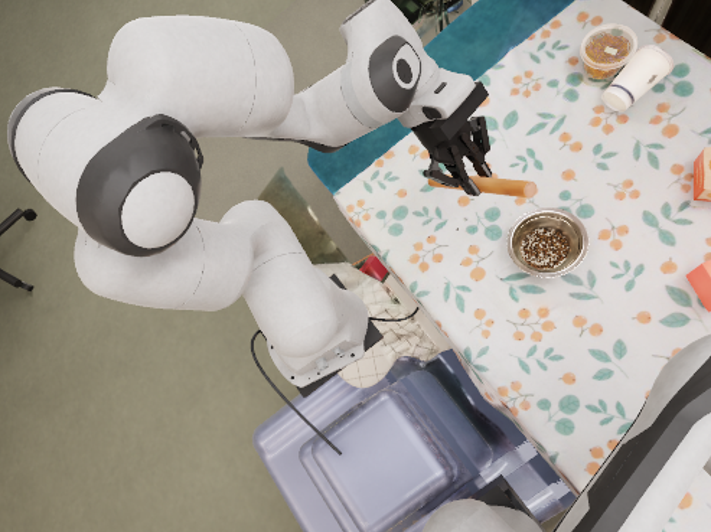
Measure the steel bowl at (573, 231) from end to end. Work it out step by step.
Physical size: about 13.5 cm
Opposite edges: (547, 207), (547, 278)
Size in pixels = 278 - 207 = 71 px
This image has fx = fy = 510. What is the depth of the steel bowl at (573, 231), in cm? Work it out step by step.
Distance from the camera = focal length * physical size / size in pixels = 510 * 13.5 / 71 = 97.0 cm
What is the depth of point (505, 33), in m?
1.105
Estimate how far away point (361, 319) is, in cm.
99.6
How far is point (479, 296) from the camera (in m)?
0.978
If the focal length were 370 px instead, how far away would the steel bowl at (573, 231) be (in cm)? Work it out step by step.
Distance from the camera = focal length * physical size / size in pixels = 370 * 13.5 / 71 = 70.4 cm
